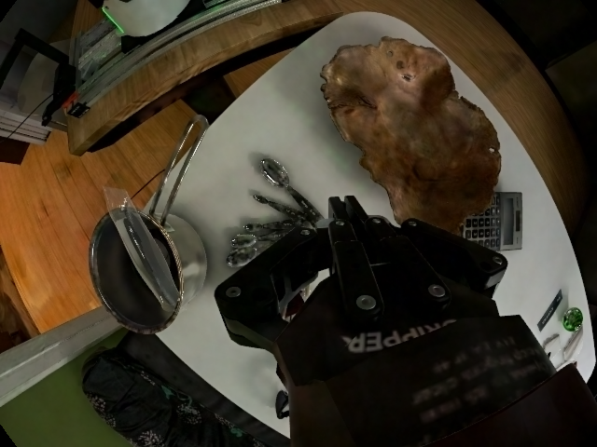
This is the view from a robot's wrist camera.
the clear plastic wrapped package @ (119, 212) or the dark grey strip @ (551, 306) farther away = dark grey strip
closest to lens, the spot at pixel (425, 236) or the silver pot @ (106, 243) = spot at pixel (425, 236)
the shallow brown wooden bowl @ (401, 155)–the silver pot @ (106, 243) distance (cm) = 46.0
